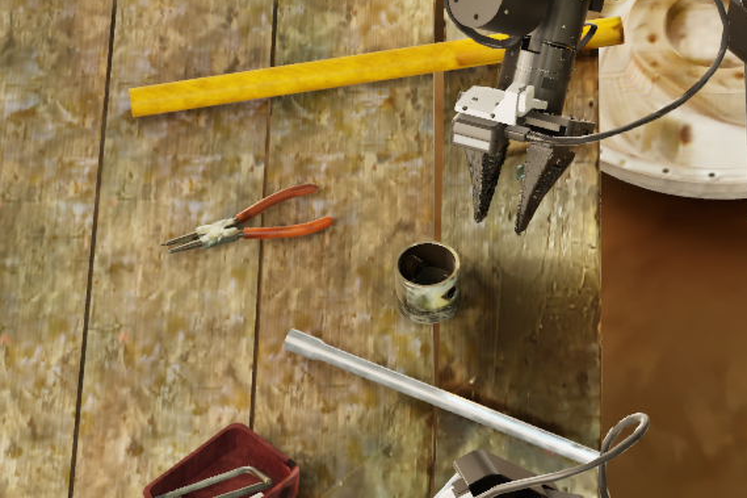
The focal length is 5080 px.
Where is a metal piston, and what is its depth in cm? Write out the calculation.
Pixel: (419, 284)
Opposite edges: (425, 240), (431, 323)
Size in the image = sqrt((431 - 425)^2 + (323 - 240)^2) = 83 px
Physical size ≈ 7.0 cm
Distance = focal length * physical size / size in the image = 5080 * 7.0 / 83 = 428.4 cm
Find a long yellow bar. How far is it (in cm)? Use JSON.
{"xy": [154, 105], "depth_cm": 446.1}
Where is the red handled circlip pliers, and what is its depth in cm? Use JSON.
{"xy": [218, 231], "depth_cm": 436.2}
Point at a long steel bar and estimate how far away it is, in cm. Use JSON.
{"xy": [507, 423], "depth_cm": 419.5}
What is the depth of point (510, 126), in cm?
405.1
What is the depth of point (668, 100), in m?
5.637
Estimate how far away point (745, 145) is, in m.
5.600
